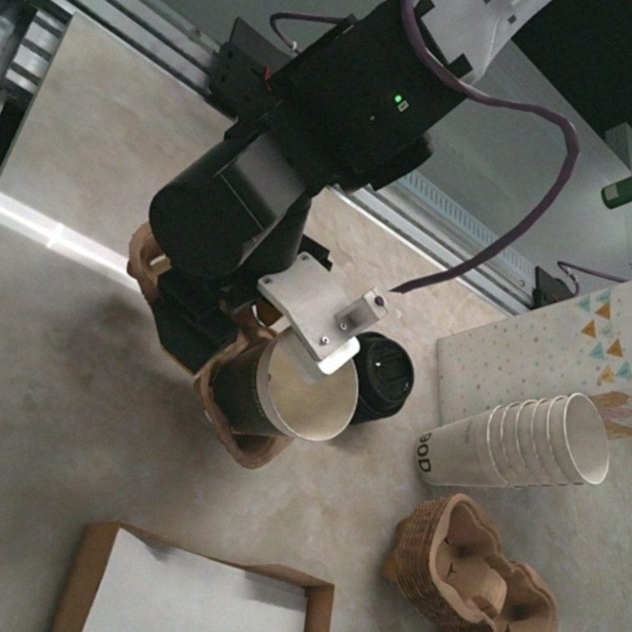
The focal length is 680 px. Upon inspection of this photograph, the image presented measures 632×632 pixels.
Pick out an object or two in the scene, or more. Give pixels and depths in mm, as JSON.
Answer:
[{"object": "stacked cup carrier", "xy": [471, 559], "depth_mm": 694}, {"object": "brown cardboard cup carrier", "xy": [401, 527], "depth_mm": 702}, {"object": "stacked paper cup", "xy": [575, 426], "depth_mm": 702}]

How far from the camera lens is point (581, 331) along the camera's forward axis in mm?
713

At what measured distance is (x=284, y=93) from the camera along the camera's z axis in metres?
0.37

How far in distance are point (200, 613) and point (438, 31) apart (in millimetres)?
428

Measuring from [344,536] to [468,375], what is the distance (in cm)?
25.5

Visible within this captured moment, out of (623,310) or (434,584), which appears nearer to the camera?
(434,584)

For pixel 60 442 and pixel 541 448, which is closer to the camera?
pixel 60 442

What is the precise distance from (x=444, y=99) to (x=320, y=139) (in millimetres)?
72

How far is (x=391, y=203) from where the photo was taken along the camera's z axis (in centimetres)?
87.6

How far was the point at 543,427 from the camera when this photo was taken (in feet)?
2.12

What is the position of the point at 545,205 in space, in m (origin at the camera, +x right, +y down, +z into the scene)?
(0.128, -0.062, 0.380)

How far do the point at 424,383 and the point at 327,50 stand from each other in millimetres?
538

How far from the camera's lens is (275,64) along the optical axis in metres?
0.78

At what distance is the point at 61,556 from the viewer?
482 mm

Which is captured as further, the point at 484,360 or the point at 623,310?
the point at 484,360

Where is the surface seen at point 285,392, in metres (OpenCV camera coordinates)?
(-0.026, 0.065, 0.577)

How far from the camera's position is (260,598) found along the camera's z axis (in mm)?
553

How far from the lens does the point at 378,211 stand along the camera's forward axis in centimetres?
85.2
